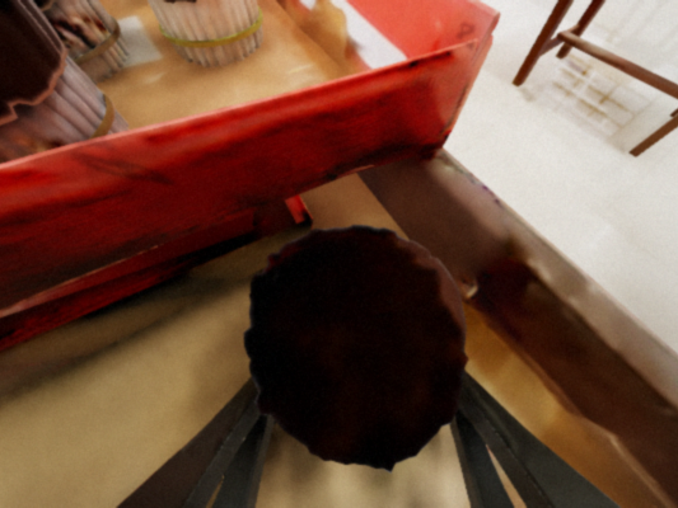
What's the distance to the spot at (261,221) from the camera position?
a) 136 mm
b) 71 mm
a
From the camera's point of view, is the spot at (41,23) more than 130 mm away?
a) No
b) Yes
a
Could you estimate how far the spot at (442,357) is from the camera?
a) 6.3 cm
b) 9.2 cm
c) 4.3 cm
a
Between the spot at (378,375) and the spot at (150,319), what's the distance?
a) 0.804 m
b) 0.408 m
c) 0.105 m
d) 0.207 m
c
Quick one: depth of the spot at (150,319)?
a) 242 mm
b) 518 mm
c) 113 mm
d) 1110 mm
c
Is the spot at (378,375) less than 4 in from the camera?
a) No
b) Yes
b
